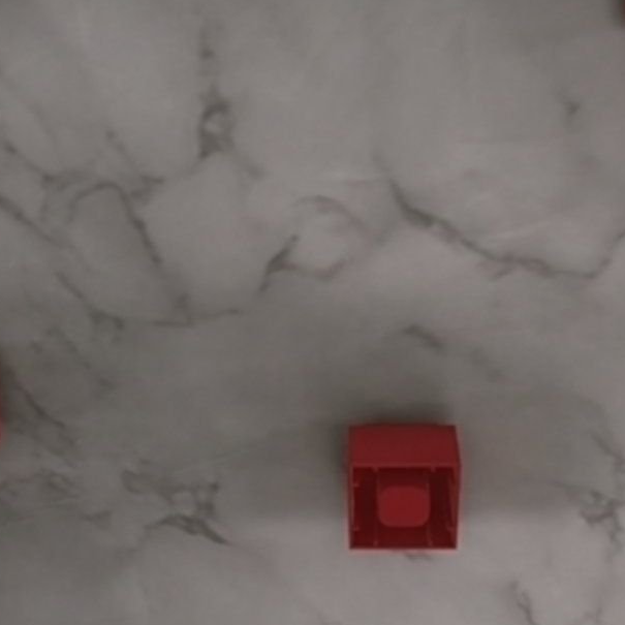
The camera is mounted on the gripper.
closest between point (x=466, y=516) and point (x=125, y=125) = point (x=125, y=125)
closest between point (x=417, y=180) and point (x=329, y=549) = point (x=417, y=180)
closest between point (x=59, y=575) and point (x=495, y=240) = point (x=495, y=240)
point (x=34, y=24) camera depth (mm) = 211
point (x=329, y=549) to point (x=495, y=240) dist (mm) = 119
